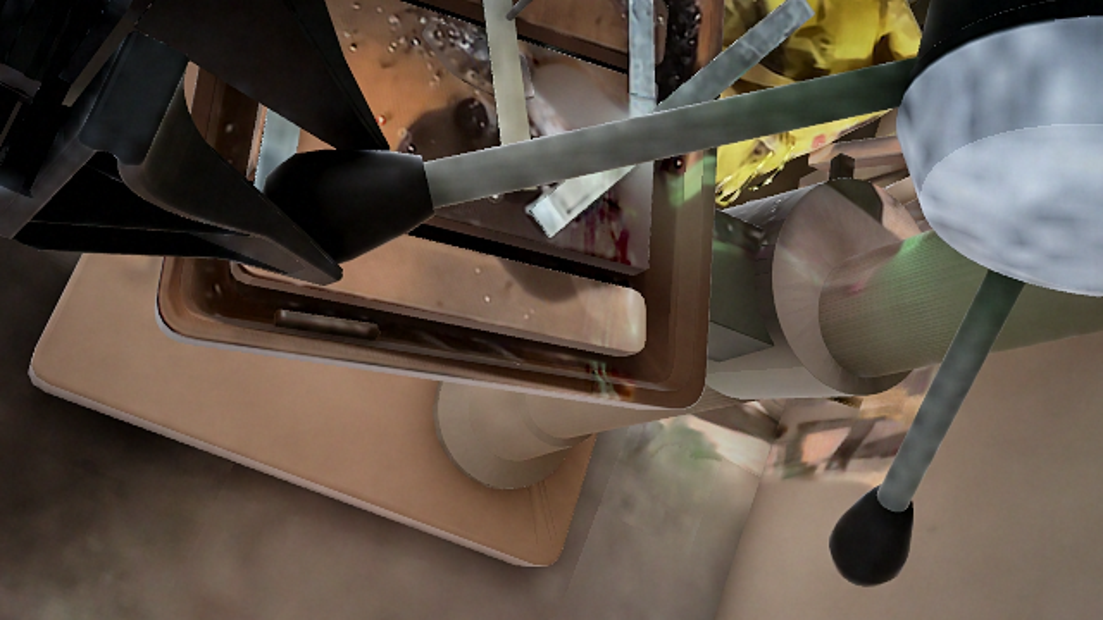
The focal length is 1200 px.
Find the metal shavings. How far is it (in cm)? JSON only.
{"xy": [471, 59], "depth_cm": 73.2}
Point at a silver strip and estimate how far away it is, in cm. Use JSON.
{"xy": [640, 42], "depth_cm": 78.8}
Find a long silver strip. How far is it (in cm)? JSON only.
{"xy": [691, 92], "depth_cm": 80.0}
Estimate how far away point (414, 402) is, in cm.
145.9
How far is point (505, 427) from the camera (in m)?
1.377
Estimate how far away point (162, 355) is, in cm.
134.0
